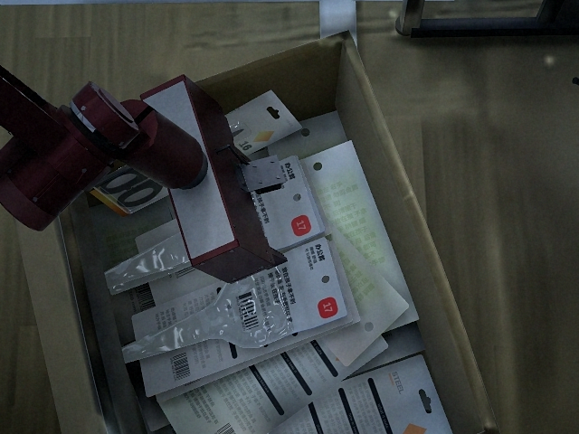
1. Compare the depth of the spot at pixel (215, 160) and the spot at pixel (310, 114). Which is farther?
The spot at pixel (310, 114) is the farther one.
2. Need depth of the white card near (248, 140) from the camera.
109.5 cm or so.
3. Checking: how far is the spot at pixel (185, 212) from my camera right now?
Depth: 89.3 cm.
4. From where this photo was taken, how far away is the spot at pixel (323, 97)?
109.6 cm from the camera.
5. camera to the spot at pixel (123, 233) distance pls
I'd say 114.4 cm.
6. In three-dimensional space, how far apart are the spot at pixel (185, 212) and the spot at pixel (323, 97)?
Around 26.2 cm, point to point.
